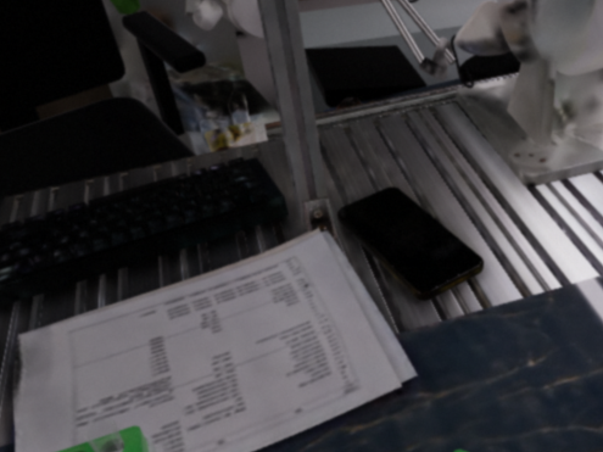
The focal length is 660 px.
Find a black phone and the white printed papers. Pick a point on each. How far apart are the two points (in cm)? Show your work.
Black phone: pixel (383, 218), depth: about 69.0 cm
White printed papers: pixel (210, 342), depth: about 57.8 cm
Gap across the image: about 18.4 cm
Depth gap = 69.0 - 57.8 = 11.2 cm
Straight-line distance = sqrt(gap across the image^2 + depth gap^2) = sqrt(18.4^2 + 11.2^2) = 21.5 cm
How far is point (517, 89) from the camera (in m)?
0.780
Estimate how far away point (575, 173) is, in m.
0.743
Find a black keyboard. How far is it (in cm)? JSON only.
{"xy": [115, 223], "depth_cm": 68.6}
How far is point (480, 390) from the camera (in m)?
0.528
